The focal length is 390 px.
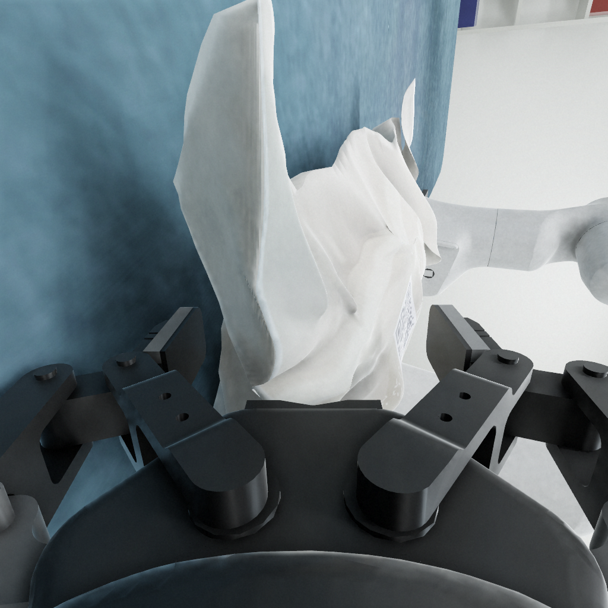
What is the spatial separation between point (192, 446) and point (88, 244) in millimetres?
80

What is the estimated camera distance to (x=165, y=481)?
0.069m

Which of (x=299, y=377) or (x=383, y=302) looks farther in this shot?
(x=383, y=302)

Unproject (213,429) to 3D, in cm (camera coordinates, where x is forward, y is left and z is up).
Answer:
(6.9, 1.6, -2.2)

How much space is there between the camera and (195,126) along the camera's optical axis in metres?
0.098

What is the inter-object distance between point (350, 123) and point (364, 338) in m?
0.252

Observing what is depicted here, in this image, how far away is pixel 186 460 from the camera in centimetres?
6.2

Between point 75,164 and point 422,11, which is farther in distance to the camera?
point 422,11

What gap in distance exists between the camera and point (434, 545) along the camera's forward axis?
0.057 meters

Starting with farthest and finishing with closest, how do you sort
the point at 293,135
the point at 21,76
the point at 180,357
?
the point at 293,135 > the point at 180,357 > the point at 21,76

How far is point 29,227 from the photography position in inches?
3.95

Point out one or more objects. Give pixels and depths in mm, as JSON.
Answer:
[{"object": "off-white bag", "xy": [309, 292], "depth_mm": 99}]

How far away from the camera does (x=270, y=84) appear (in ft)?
0.283

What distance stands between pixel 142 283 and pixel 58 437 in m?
0.056

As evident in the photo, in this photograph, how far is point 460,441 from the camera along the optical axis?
0.223ft

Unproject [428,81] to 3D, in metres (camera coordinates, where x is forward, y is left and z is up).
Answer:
(0.685, -0.217, 0.386)

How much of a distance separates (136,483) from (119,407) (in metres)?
0.041

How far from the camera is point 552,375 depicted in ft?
0.342
